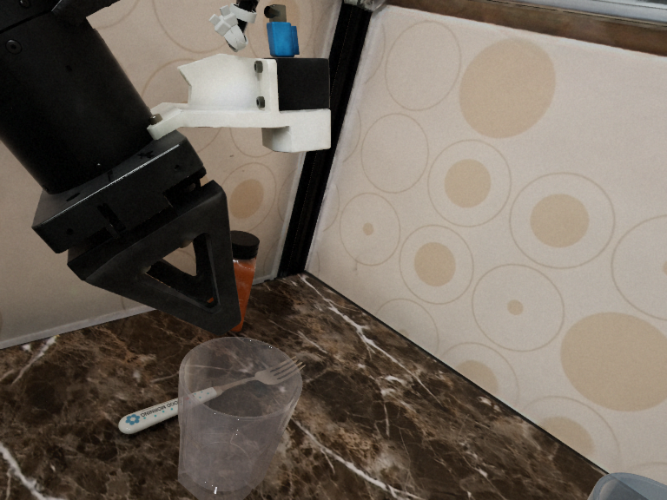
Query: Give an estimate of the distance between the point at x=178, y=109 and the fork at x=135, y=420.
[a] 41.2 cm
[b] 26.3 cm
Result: b
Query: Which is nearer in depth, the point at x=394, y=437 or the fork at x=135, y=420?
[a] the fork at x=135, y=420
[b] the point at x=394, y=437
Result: a
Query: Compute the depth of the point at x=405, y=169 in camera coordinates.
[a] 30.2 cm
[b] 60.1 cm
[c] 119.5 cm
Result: b
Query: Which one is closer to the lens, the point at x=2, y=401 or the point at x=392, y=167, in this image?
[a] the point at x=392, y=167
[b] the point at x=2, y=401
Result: b
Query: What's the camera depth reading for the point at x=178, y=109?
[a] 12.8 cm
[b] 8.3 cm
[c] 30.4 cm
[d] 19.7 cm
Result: d
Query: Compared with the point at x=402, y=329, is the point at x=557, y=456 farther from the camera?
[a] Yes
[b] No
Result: b
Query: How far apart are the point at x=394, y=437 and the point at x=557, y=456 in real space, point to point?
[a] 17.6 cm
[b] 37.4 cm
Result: a
